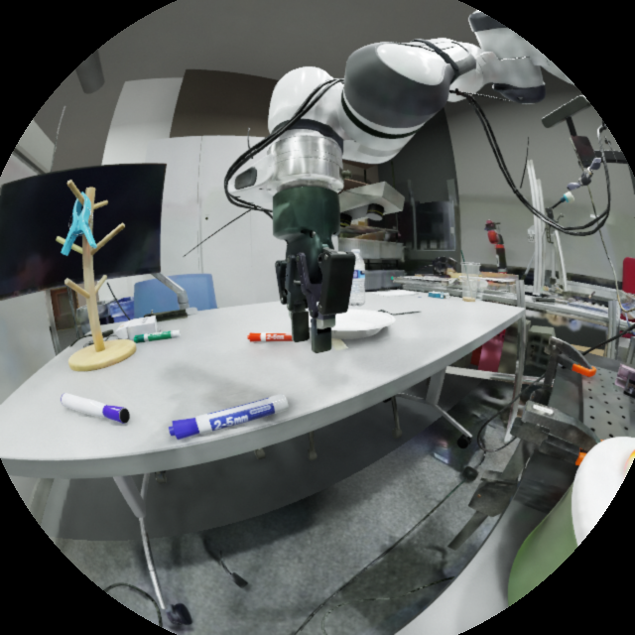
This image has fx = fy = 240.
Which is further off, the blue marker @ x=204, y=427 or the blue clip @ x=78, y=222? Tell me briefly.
The blue clip, I'd say.
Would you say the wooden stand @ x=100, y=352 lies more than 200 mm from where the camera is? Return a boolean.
True
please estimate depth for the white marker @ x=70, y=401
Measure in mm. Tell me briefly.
Looks like 167 mm.
